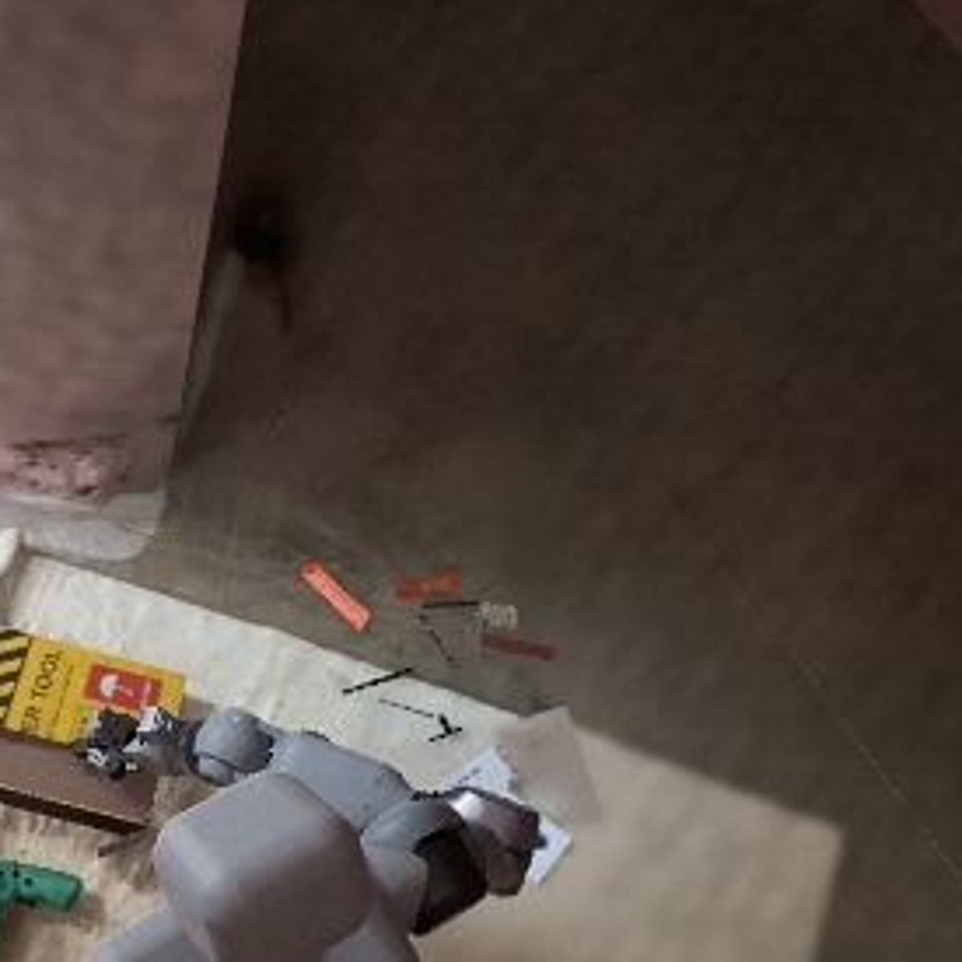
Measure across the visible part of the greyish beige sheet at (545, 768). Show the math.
True span ≈ 17.4 cm
Endpoints: (528, 717), (564, 825)
Apparent span = sqrt((564 - 528)^2 + (825 - 717)^2) = 114 px
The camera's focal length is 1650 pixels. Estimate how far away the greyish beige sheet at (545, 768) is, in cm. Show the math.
Distance from the camera = focal length * true span / apparent span = 1650 * 17.4 / 114 = 251.8 cm
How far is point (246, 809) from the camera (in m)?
1.359
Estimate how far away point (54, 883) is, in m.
2.316
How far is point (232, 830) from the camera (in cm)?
133.9
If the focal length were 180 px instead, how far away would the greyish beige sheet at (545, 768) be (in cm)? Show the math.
Distance from the camera = focal length * true span / apparent span = 180 * 17.4 / 114 = 27.5 cm
